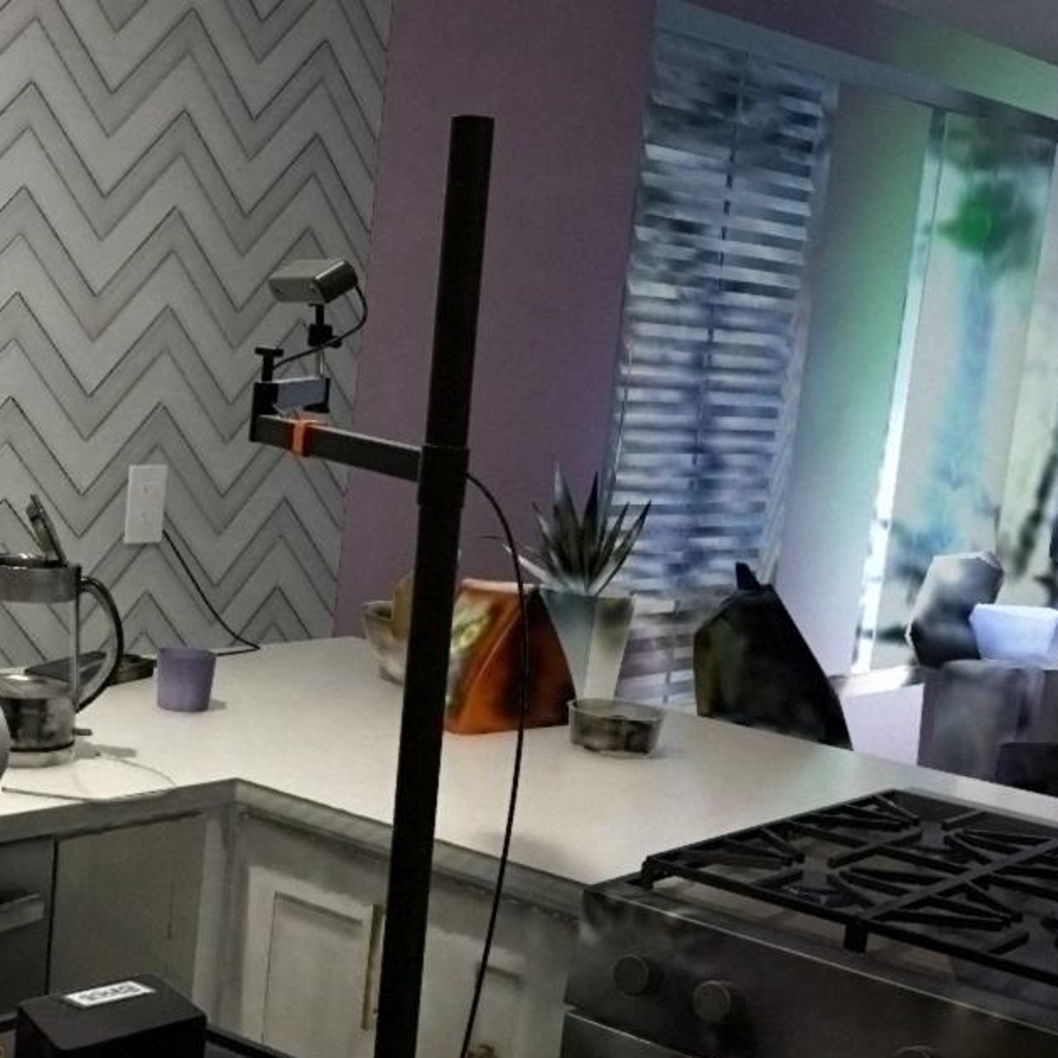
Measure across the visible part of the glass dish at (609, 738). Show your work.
Real size ≈ 12.3 cm
Edges: (569, 728), (661, 728)
Size in pixels = 661 − 569 = 92 px
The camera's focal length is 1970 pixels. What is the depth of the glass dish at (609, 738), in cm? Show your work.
Depth = focal length × real size / size in pixels = 1970 × 12.3 / 92 = 263.4 cm
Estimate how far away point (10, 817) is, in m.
2.13
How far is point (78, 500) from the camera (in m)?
2.96
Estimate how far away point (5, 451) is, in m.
2.85
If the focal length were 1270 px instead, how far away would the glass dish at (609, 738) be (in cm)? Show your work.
Depth = focal length × real size / size in pixels = 1270 × 12.3 / 92 = 169.8 cm
